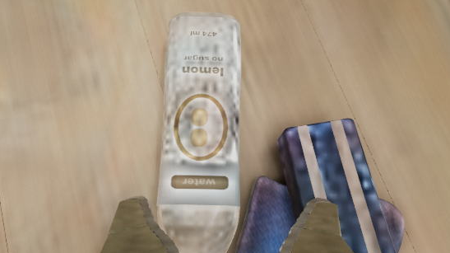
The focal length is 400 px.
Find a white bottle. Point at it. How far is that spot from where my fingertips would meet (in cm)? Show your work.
Where the fingertips would meet: at (227, 211), depth ≈ 21.8 cm
White bottle: at (206, 164), depth ≈ 27.1 cm
Forward = object depth − fingertip depth = 27.1 − 21.8 = 5.3 cm
Right of the fingertips ≈ -1.4 cm
Down from the fingertips ≈ -1.8 cm
Distance = √(forward² + right² + down²) = √(5.3² + (-1.4)² + (-1.8)²) = 5.8 cm
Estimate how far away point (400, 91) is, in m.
0.36
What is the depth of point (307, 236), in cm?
15.8
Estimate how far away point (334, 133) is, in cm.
28.8
